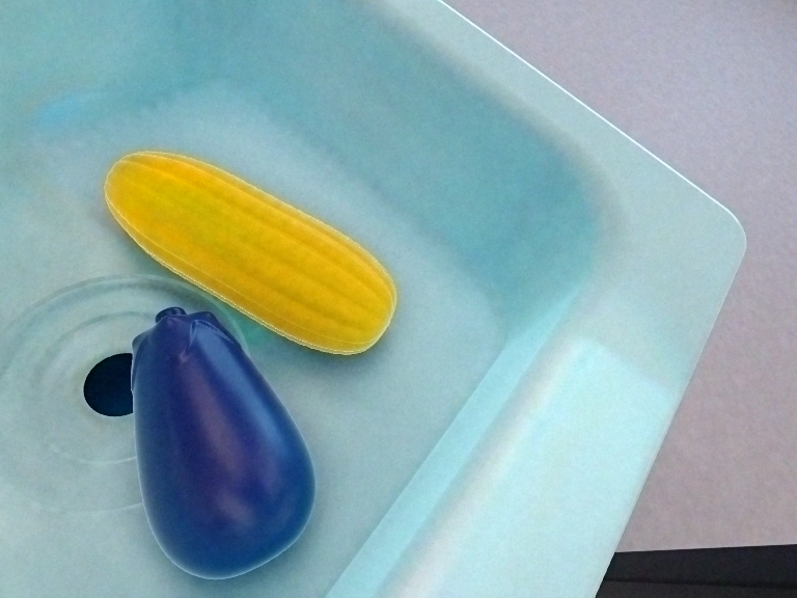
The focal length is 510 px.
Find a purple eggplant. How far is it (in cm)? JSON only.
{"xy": [200, 438], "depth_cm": 10.1}
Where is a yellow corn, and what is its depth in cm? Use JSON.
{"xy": [221, 242], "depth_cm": 12.9}
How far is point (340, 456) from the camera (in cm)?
14.1
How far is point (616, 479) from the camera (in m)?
0.093
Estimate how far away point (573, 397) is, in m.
0.099
